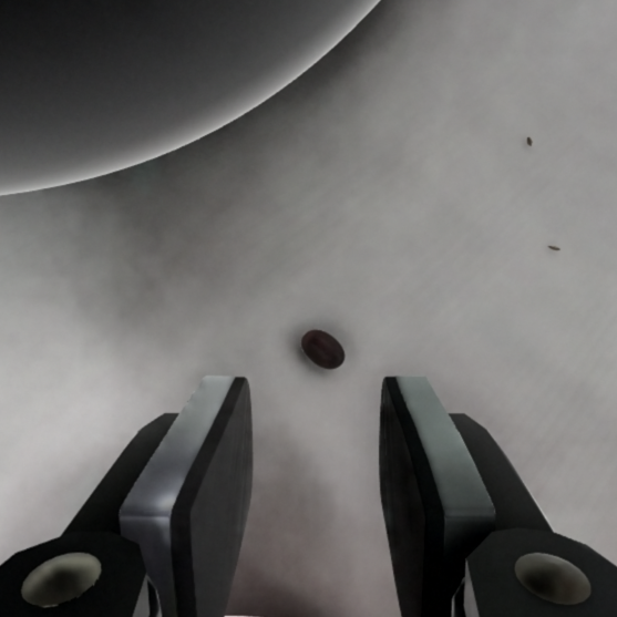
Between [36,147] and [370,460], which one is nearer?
[36,147]

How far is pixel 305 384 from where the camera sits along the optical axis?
0.125m

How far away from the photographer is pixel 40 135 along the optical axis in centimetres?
6.2

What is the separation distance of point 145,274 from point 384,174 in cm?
6.1

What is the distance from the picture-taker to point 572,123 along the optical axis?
11.5 centimetres

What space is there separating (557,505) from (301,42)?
0.121 metres

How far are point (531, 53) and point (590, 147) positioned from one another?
25mm

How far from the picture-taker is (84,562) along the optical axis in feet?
0.130

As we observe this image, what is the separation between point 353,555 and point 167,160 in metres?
0.108

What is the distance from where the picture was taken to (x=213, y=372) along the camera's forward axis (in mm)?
125

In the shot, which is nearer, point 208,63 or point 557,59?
point 208,63

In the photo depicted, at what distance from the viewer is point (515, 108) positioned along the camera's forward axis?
11.5cm

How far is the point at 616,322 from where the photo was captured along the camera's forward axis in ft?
0.395

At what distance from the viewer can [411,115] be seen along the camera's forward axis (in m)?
0.116

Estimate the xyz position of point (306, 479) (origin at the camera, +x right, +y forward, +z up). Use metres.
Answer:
(0.000, 0.128, -0.043)

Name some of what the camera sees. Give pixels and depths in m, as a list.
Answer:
- dark brown bean (318, 340): 0.118 m

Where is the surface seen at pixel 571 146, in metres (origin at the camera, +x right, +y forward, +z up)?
(0.060, 0.115, 0.037)
